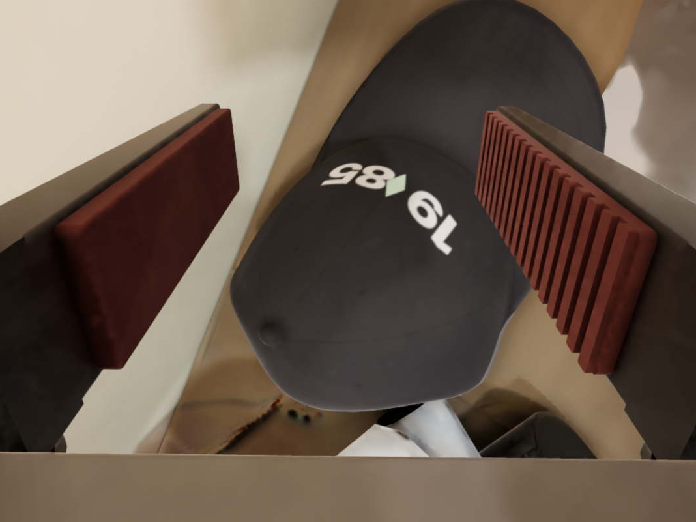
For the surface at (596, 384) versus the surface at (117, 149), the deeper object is the surface at (596, 384).
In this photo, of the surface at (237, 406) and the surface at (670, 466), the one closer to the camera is the surface at (670, 466).
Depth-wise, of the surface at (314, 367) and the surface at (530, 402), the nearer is the surface at (314, 367).
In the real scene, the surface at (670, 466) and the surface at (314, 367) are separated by 18 cm, point to point.
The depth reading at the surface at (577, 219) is 6 cm.
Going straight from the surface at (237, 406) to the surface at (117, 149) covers 27 cm.
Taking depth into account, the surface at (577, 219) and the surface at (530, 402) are 21 cm apart.
